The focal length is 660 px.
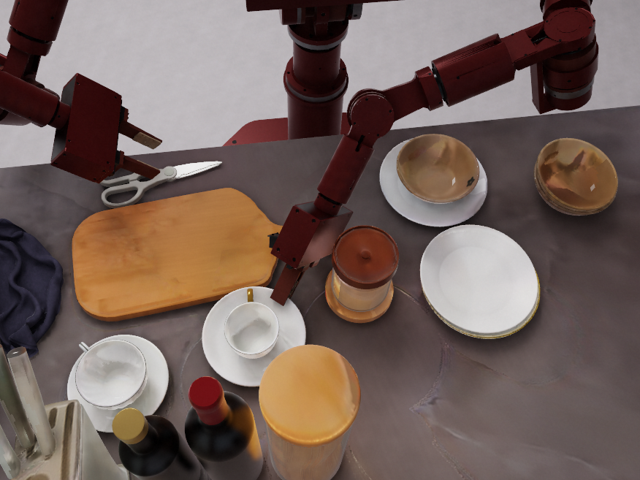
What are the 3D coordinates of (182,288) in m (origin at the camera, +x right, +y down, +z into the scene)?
(-0.202, 0.071, 0.966)

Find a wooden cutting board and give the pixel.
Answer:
(120,280)

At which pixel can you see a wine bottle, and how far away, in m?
(234, 451), 0.665 m

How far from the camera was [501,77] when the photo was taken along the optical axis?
863 mm

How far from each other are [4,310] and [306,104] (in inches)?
29.80

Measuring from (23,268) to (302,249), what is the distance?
0.45 metres

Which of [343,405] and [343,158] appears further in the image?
[343,158]

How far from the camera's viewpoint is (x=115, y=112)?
3.212 ft

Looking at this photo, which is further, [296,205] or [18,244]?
[18,244]

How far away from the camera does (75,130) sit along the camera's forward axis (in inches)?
35.92

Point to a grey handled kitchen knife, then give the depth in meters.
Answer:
(29,385), 0.660 meters

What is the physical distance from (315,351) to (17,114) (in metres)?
0.55

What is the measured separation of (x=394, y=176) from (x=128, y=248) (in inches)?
17.22

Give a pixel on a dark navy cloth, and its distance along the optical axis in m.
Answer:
(17, 299), 0.965 m

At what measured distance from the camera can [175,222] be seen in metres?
1.02

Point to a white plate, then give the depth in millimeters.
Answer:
(462, 269), 992 millimeters

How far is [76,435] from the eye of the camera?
69.5 centimetres

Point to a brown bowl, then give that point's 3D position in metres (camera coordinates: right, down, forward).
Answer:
[560, 167], at (0.397, -0.119, 1.078)

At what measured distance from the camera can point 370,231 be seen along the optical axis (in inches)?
35.41

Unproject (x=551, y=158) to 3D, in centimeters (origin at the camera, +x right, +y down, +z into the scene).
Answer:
(37.7, -13.2, 106.8)

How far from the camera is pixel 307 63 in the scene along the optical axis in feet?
4.46

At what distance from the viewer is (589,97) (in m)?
0.95

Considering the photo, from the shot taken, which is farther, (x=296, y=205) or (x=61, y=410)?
(x=296, y=205)
